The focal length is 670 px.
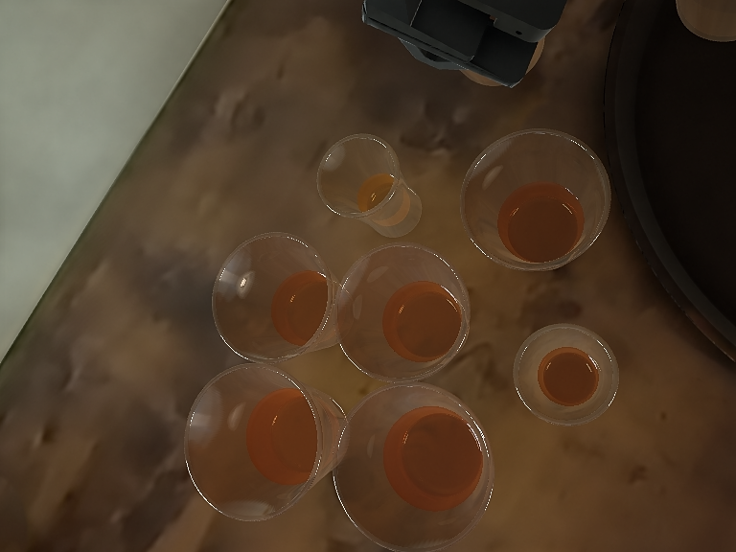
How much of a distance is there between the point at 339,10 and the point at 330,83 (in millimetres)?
52

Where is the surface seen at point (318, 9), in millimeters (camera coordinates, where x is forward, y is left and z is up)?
(451, 33, 178)

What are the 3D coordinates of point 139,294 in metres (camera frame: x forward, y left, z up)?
(0.457, 0.155, -0.013)

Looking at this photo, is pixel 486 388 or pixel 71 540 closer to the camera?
pixel 486 388

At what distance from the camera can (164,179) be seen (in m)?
0.467

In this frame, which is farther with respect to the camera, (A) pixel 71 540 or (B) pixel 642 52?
(A) pixel 71 540

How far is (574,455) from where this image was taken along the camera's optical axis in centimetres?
35.4

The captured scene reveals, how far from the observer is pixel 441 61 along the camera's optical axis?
1.023 ft

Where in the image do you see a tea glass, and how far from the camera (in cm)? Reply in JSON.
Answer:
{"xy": [386, 324], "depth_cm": 37.2}

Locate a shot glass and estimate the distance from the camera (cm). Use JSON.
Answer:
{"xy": [571, 376], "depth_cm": 32.7}

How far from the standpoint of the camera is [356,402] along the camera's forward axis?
0.396 meters

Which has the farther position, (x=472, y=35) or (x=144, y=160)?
(x=144, y=160)

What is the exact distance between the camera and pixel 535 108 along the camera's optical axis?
1.287ft

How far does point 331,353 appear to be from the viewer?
0.406 m

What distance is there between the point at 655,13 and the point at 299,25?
22.1 cm

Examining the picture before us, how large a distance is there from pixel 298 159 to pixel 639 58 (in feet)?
0.688

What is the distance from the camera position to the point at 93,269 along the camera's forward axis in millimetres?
473

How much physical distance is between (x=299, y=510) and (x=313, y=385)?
7.3cm

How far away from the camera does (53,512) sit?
1.475 ft
